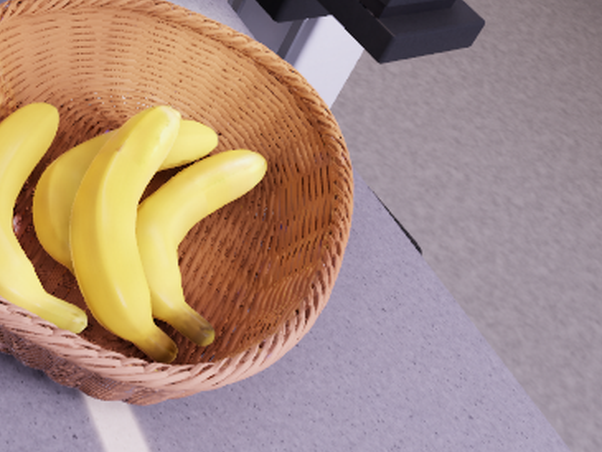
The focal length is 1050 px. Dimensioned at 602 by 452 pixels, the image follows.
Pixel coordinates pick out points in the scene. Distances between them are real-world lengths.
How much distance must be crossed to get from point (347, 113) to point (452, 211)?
0.33m

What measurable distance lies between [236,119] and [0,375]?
30.8 cm

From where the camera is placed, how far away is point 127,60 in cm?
82.6

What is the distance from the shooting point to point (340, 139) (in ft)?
2.57

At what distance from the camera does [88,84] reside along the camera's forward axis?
0.82 metres

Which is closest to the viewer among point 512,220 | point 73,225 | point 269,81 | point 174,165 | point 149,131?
point 73,225

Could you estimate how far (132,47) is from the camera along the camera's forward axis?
32.37 inches

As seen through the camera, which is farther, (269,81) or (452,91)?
(452,91)

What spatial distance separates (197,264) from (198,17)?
20.5cm

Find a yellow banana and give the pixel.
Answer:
(126, 175)

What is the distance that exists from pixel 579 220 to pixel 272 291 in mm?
1876

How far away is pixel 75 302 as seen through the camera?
67.6 cm

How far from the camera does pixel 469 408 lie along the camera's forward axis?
769 mm

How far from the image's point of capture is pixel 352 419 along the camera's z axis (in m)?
0.72

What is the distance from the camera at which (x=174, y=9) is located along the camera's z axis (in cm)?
81.6

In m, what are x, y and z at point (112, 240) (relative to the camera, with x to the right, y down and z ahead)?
(-0.115, 0.009, 0.636)

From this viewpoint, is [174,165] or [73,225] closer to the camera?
[73,225]

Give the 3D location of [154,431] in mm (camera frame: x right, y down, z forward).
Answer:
(-90, 125, 643)
